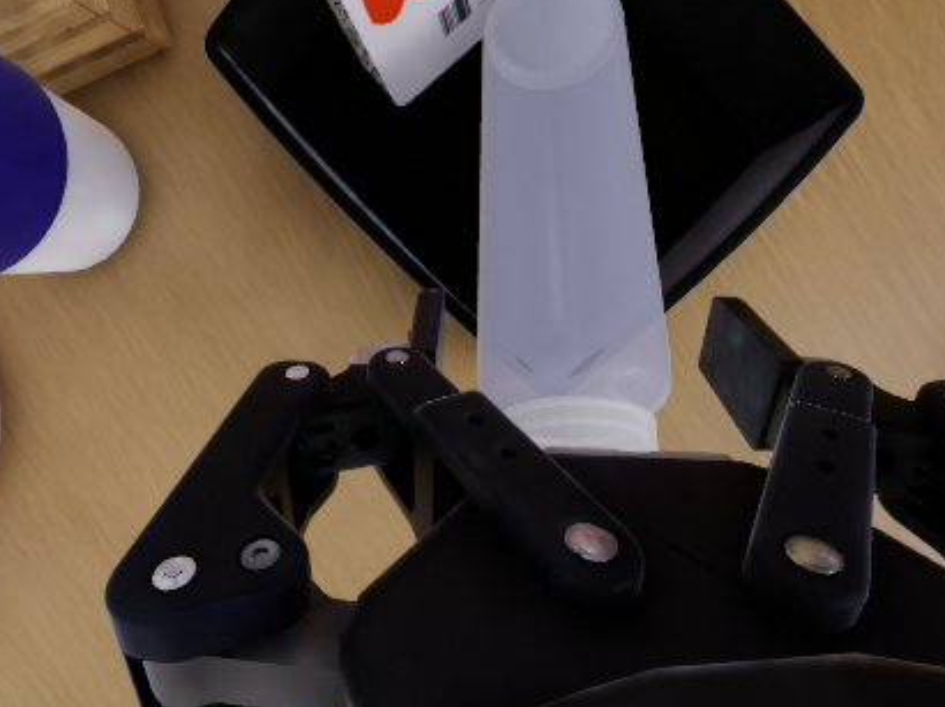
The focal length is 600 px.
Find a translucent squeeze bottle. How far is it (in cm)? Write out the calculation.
Pixel: (570, 90)
Opposite edges: (479, 188), (647, 188)
Size in the image = 647 - 479 = 168 px
Real size ~ 4.8 cm
Depth = focal length * real size / size in the image = 600 * 4.8 / 168 = 17.1 cm
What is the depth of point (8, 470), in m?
0.271
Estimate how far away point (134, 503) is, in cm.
26.9
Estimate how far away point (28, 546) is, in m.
0.272
